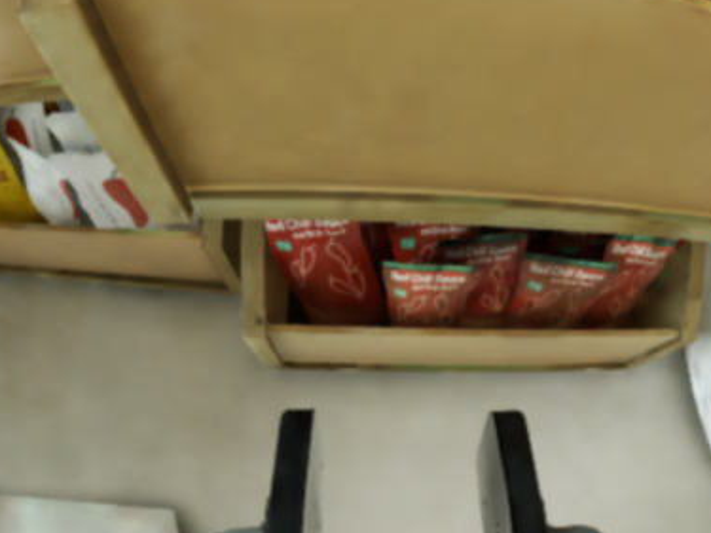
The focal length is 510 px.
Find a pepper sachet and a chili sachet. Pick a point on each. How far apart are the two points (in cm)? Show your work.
Pepper sachet: pixel (36, 171), depth ≈ 14.0 cm
Chili sachet: pixel (416, 287), depth ≈ 15.3 cm
Gap in the image plane ≈ 12.9 cm
Depth gap = 15.3 − 14.0 = 1.3 cm
Total distance = √(gap in the image plane² + depth gap²) = √(12.9² + 1.3²) = 13.0 cm
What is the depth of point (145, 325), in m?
0.212
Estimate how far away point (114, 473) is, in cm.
19.0
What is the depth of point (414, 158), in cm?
7.2
